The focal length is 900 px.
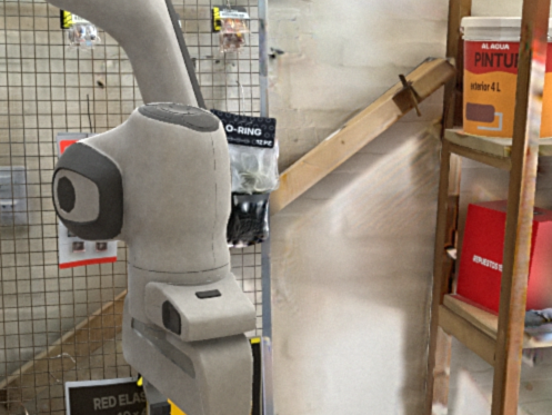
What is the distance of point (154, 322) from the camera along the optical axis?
73.8 cm

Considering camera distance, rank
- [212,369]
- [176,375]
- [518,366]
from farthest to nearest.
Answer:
1. [518,366]
2. [176,375]
3. [212,369]

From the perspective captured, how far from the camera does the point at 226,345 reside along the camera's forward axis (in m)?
0.715

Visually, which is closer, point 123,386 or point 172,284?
point 172,284

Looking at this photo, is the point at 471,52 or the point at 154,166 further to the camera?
the point at 471,52

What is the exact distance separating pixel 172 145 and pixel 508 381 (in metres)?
1.097

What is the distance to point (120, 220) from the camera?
0.755 meters

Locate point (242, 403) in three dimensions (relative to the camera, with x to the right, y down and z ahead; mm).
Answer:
(-27, 156, 716)

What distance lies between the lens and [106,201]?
2.466ft

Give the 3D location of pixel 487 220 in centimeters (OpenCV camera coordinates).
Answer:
(42.8, 2.7, 182.3)

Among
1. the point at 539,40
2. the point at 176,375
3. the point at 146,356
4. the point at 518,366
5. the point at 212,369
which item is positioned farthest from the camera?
the point at 518,366

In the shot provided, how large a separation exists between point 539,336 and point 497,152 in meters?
0.352

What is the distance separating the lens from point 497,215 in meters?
1.798

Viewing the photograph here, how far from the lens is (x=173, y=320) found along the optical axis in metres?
0.715

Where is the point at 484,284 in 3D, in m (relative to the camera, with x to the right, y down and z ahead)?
(0.423, 0.155, 1.820)

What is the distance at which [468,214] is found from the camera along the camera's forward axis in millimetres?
1876

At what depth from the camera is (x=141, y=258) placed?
0.743 m

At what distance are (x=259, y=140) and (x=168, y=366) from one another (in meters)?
0.935

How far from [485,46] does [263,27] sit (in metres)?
0.413

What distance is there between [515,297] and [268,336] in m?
0.472

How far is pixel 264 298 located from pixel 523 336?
1.603 ft

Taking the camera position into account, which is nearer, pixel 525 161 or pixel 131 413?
pixel 525 161

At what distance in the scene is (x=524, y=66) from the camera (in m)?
1.543
